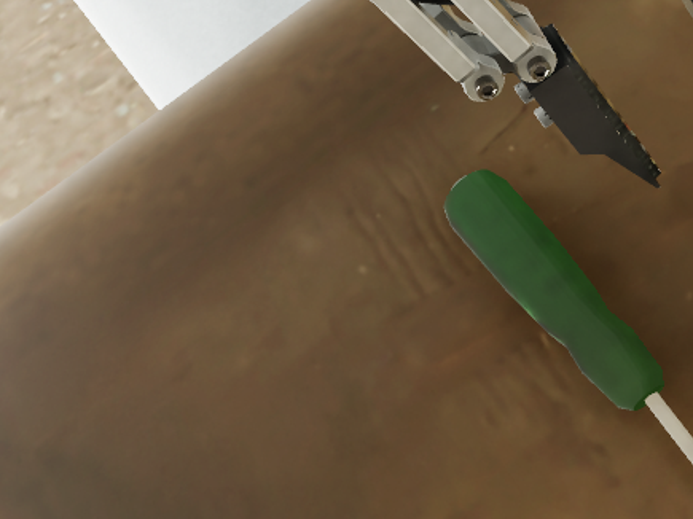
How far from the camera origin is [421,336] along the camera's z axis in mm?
362

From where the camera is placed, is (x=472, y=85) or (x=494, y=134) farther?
(x=494, y=134)

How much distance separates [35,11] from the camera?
1181 millimetres

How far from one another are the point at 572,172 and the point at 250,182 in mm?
121

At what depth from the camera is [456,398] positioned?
0.350m

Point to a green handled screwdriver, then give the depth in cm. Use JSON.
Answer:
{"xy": [544, 290], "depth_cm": 33.1}

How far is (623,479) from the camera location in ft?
1.065

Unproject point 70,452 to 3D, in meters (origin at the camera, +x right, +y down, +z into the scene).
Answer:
(-0.097, 0.068, 0.382)

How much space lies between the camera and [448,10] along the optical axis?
26.0 cm

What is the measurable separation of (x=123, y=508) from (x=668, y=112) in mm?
234

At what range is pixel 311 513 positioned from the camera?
1.145 ft

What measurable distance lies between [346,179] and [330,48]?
2.49 inches

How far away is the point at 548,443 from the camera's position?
13.21 inches

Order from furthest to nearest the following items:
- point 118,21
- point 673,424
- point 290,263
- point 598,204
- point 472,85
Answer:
point 118,21, point 290,263, point 598,204, point 673,424, point 472,85

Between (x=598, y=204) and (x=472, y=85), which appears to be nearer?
(x=472, y=85)

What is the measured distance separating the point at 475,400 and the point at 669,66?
5.51 inches

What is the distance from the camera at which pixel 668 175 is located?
14.11 inches

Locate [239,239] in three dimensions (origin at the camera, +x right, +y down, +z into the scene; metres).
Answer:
(-0.039, -0.007, 0.396)
